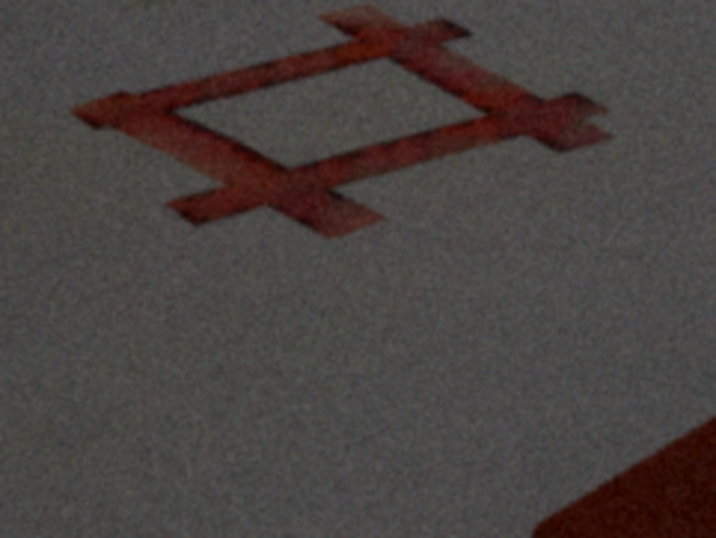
Query: What's the distance to the spot at 292,233 from the camera position? A rough figure will do. Tell me briefly.
Result: Roughly 61 centimetres.
Query: closest to cam between the spot at 405,138 and the spot at 289,355? Tell me briefly.
Result: Looks like the spot at 289,355.
Query: Tell me the distance from the camera to the spot at 479,444. A rough figure will do. Tell me briefly.
Result: 52 centimetres from the camera.
